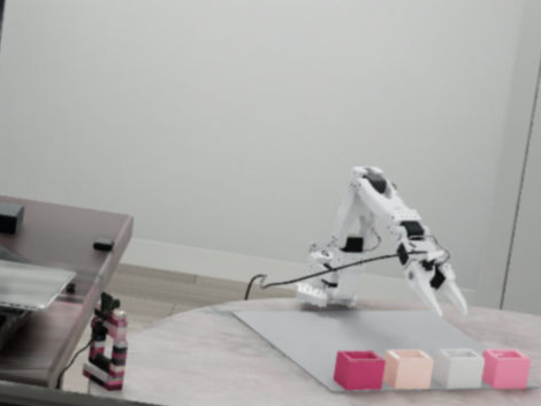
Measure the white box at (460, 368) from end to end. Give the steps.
True size ≈ 8.0 cm
Edge pixels: (433, 368), (483, 368)
Apparent size = 483 - 433 = 50 px
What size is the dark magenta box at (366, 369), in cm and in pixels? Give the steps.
True size ≈ 7.8 cm
Edge pixels: (334, 369), (384, 369)
Apparent size = 384 - 334 = 50 px
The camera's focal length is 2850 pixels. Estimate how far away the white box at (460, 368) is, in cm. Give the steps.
Distance = focal length * true size / apparent size = 2850 * 8.0 / 50 = 456.0 cm
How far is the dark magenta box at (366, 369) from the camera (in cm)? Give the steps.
Distance = focal length * true size / apparent size = 2850 * 7.8 / 50 = 444.6 cm
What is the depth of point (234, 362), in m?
4.515
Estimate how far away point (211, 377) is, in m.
4.428
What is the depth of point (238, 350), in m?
4.580
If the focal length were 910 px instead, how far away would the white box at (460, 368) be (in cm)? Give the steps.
Distance = focal length * true size / apparent size = 910 * 8.0 / 50 = 145.6 cm
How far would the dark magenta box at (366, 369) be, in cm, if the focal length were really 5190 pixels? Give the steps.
Distance = focal length * true size / apparent size = 5190 * 7.8 / 50 = 809.6 cm
